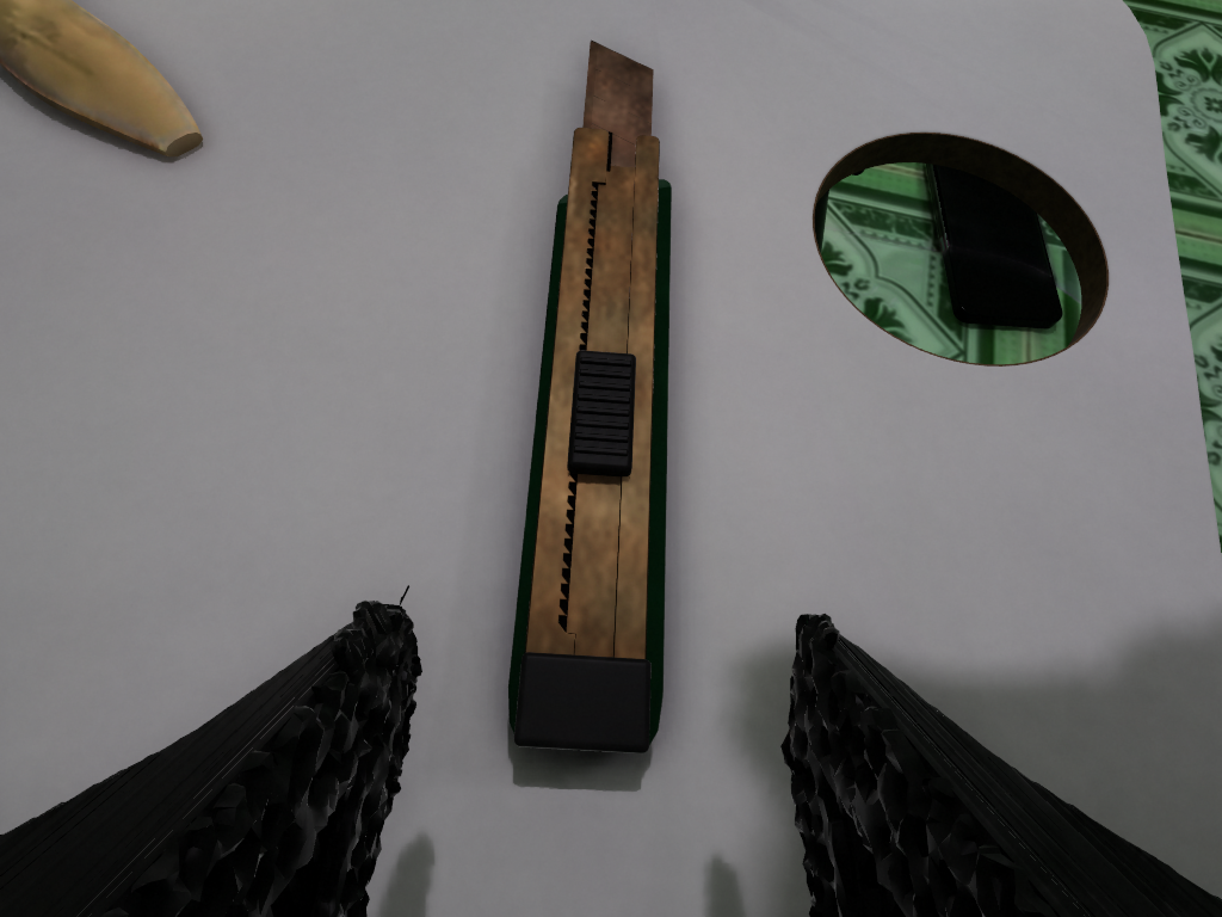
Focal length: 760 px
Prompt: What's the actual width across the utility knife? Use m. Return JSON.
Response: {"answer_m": 0.028}

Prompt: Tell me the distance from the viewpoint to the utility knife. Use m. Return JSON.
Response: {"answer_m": 0.161}

